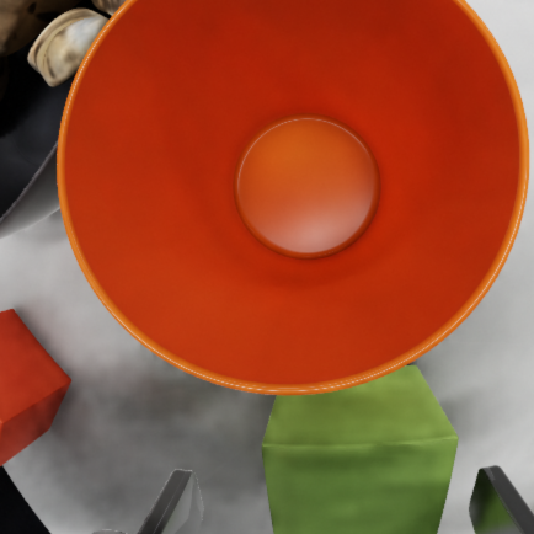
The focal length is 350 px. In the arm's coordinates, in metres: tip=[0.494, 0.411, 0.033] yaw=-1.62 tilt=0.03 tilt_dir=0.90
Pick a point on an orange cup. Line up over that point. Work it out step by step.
Orange cup: pixel (251, 94)
Spot straight below the gripper: (335, 416)
Offset right in the image ≈ -0.026 m
Offset up in the image ≈ 0.121 m
Image right, in the arm's axes = (cos(yaw), sin(yaw)) = (cos(-1.62), sin(-1.62)) = (-0.049, -0.999)
Image up, in the arm's axes = (-sin(yaw), cos(yaw)) = (0.999, -0.049)
Move = offset right * image right + offset up * image up = -0.026 * (-0.049, -0.999) + 0.121 * (0.999, -0.049) = (0.122, 0.020) m
Goal = tip + move = (0.494, 0.411) + (0.122, 0.020) = (0.616, 0.431) m
Distance to move = sqrt(0.122^2 + 0.020^2) = 0.124 m
Already lined up (within 0.02 m)? 0.124 >= 0.02, so no
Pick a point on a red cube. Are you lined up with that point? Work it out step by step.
Red cube: pixel (6, 369)
Spot straight below the gripper: (335, 416)
Offset right in the image ≈ -0.149 m
Offset up in the image ≈ 0.017 m
Image right, in the arm's axes = (cos(yaw), sin(yaw)) = (cos(-1.62), sin(-1.62)) = (-0.049, -0.999)
Image up, in the arm's axes = (-sin(yaw), cos(yaw)) = (0.999, -0.049)
Move = offset right * image right + offset up * image up = -0.149 * (-0.049, -0.999) + 0.017 * (0.999, -0.049) = (0.024, 0.148) m
Goal = tip + move = (0.494, 0.411) + (0.024, 0.148) = (0.518, 0.559) m
Distance to move = sqrt(0.024^2 + 0.148^2) = 0.150 m
Lined up (within 0.02 m)? 0.150 >= 0.02, so no
